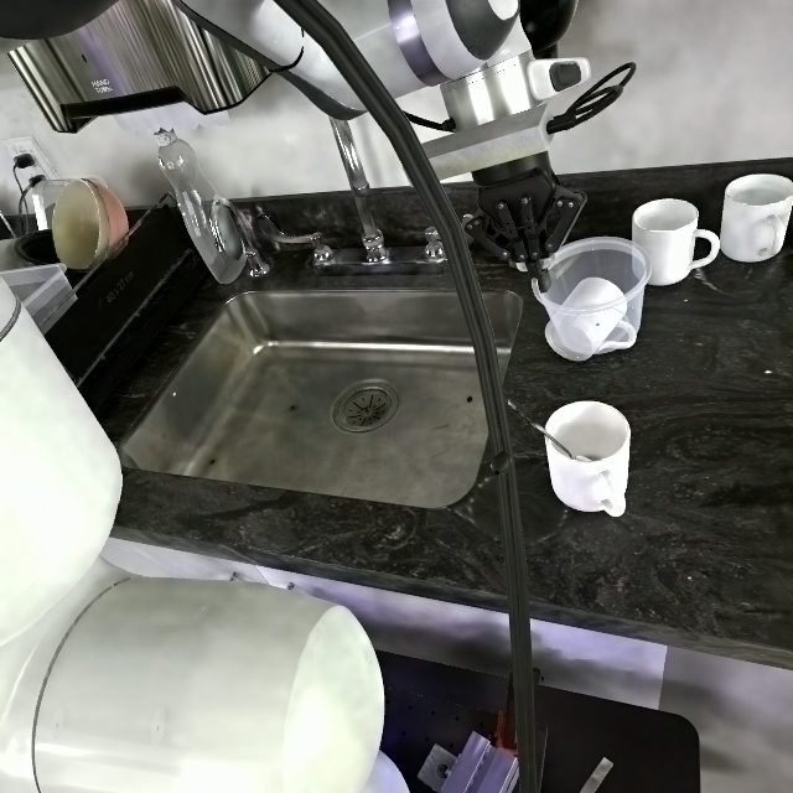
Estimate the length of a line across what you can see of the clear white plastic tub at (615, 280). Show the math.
Actual size ≈ 10.9 cm
Opposite edges: (551, 319), (651, 263)
Apparent size = √((651 - 551)² + (319 - 263)²) = 115 px
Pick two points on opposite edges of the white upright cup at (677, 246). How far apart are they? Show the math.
Actual size ≈ 10.5 cm
Opposite edges: (661, 199), (687, 274)
Apparent size = √((687 - 661)² + (274 - 199)²) = 79 px
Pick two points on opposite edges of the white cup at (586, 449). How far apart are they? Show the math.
Actual size ≈ 11.1 cm
Opposite edges: (583, 511), (589, 401)
Apparent size = √((589 - 583)² + (511 - 401)²) = 110 px
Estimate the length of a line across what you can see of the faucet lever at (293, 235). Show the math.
Actual size ≈ 11.5 cm
Opposite edges: (259, 223), (321, 245)
Apparent size = √((321 - 259)² + (245 - 223)²) = 66 px
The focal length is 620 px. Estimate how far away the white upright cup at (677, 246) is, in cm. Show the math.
Depth = focal length · actual size / apparent size = 620 · 10.5 / 79 = 82.4 cm
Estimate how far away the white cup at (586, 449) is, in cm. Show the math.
Depth = focal length · actual size / apparent size = 620 · 11.1 / 110 = 62.6 cm
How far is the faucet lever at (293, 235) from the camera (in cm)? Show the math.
Depth = focal length · actual size / apparent size = 620 · 11.5 / 66 = 108.0 cm
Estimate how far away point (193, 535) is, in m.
0.742
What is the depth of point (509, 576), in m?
0.205
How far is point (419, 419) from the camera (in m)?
0.979
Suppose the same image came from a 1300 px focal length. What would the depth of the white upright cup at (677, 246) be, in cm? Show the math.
Depth = focal length · actual size / apparent size = 1300 · 10.5 / 79 = 172.8 cm
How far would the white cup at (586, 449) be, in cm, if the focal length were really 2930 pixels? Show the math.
Depth = focal length · actual size / apparent size = 2930 · 11.1 / 110 = 295.7 cm
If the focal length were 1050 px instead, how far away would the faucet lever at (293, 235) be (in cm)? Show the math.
Depth = focal length · actual size / apparent size = 1050 · 11.5 / 66 = 183.0 cm
